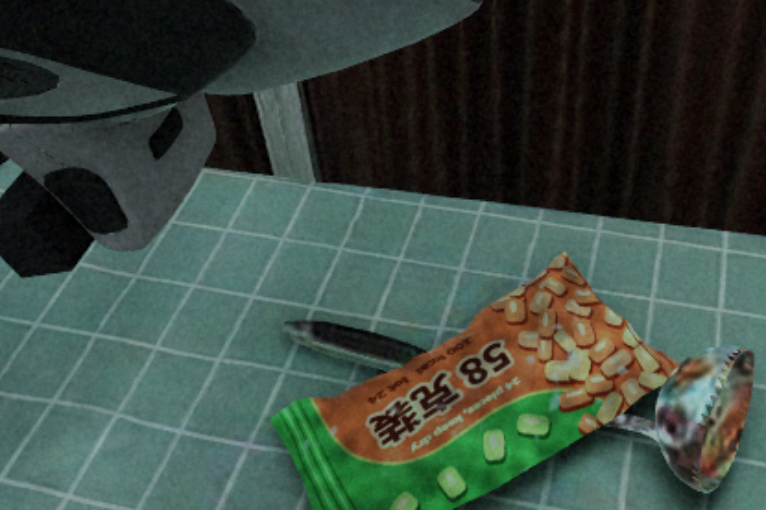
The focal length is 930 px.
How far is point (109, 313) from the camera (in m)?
0.549
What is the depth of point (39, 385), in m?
0.514
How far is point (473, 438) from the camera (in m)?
0.448
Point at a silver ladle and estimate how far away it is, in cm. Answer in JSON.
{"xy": [685, 411], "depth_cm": 41.9}
